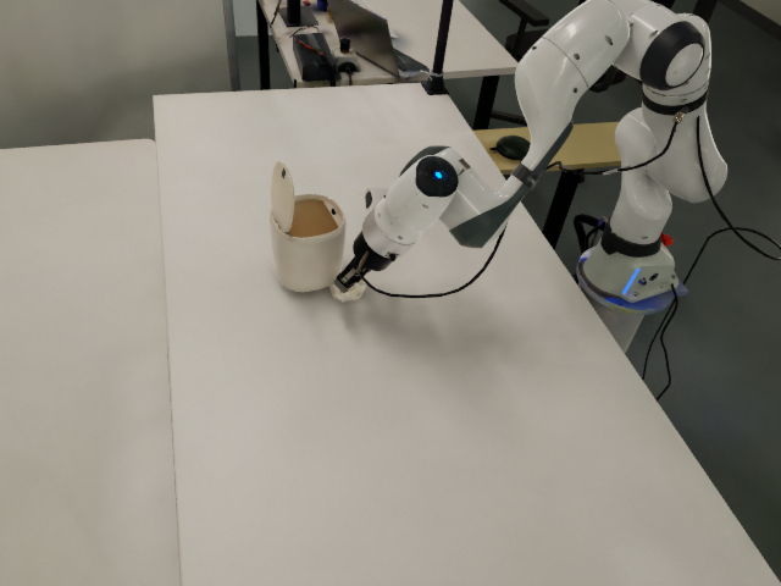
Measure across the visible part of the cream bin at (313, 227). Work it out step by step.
True span ~ 13.7 cm
Opposite edges: (269, 226), (346, 226)
Span in pixels = 346 - 269 = 77 px
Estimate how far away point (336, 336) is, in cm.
116.8
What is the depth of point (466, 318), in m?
1.232
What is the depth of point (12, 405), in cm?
101.0
